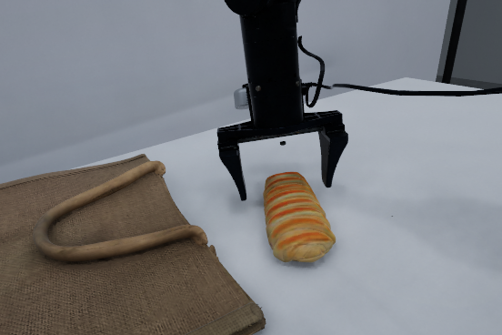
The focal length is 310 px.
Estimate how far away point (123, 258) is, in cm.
30.1
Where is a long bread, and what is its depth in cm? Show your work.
Location: (285, 197)
Opposite edges: (265, 230), (320, 206)
Size in the image = sqrt((320 - 265)^2 + (230 - 206)^2) = 60 px
Real size ≈ 6.7 cm
Depth = focal length * real size / size in the image = 310 * 6.7 / 60 = 34.6 cm
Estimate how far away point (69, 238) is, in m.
0.320
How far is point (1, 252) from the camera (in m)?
0.306
